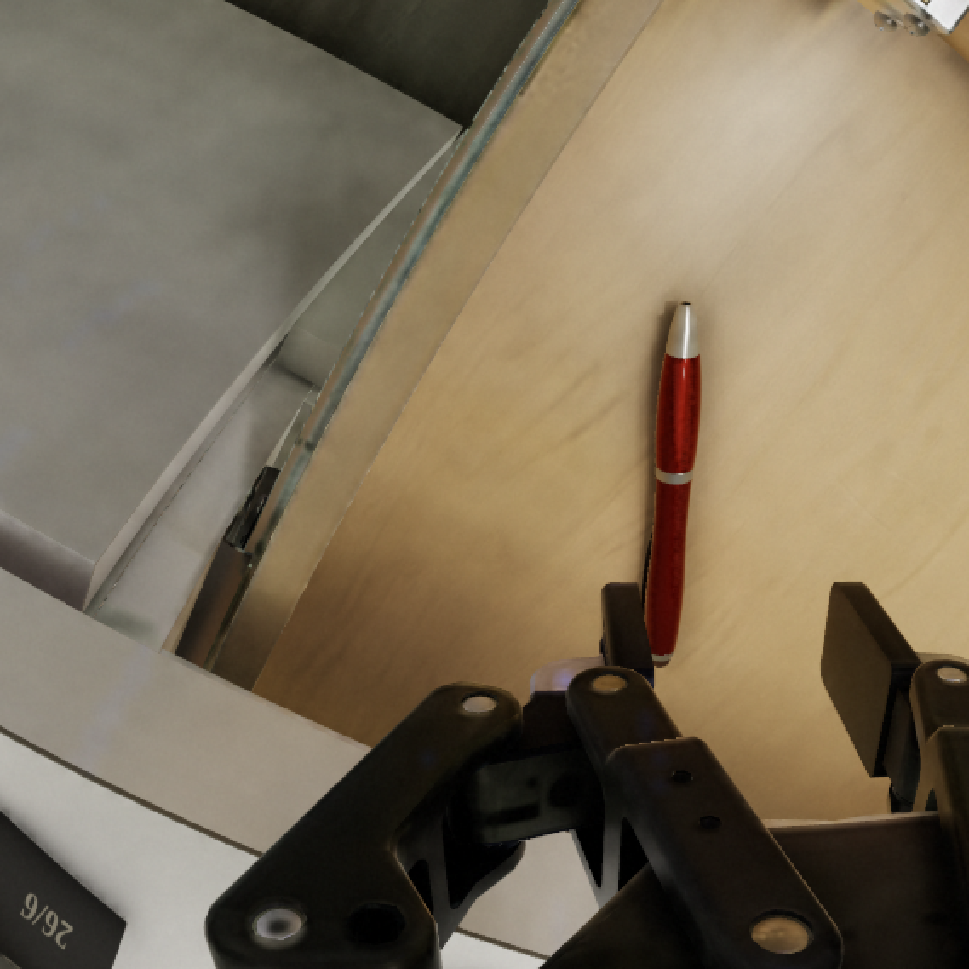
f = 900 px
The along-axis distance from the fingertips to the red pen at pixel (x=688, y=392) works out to 4.1 in.
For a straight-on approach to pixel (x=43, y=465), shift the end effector 6.4 in to the left and 1.0 in up.
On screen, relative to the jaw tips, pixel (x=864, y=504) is higher.
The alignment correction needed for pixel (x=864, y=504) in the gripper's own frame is 2.8 in to the right and 0.7 in down.
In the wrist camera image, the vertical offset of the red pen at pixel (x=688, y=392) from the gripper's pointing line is 1.0 in up.
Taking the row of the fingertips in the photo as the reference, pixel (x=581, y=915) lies below it.
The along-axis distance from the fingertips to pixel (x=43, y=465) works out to 1.2 in.
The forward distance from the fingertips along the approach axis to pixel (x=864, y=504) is 5.0 in.
